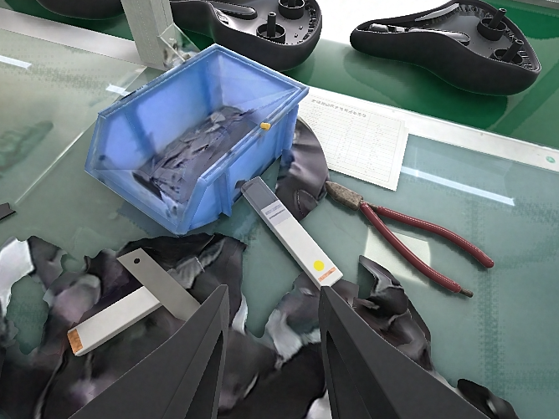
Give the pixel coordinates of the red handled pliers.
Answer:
[354,203]

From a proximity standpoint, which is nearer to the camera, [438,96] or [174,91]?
[174,91]

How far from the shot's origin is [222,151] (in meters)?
0.300

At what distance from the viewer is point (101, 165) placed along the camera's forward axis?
24.6cm

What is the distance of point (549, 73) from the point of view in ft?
1.566

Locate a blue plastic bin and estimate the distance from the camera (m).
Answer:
(147, 129), 0.267 m

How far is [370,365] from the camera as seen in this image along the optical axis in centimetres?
6.0

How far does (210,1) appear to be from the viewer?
42.4cm

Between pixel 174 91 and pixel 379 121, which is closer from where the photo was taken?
pixel 174 91

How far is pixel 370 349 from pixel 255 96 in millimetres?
286

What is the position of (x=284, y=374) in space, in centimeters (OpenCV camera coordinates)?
(0.3, 10.9, 19.6)

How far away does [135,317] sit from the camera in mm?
212

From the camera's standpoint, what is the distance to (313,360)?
0.194 metres

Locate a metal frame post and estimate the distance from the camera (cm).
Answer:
(146, 2), 31.3 cm

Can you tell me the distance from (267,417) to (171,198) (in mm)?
185

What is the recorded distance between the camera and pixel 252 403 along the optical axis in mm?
194

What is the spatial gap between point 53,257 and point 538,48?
78.3 centimetres

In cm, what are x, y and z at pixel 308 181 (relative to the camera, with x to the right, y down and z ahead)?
(2.8, -2.9, 28.9)

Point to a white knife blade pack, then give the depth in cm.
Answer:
(253,187), 27.9 cm

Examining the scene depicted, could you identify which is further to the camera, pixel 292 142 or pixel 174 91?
pixel 292 142

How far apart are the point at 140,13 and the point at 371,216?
13.78 inches
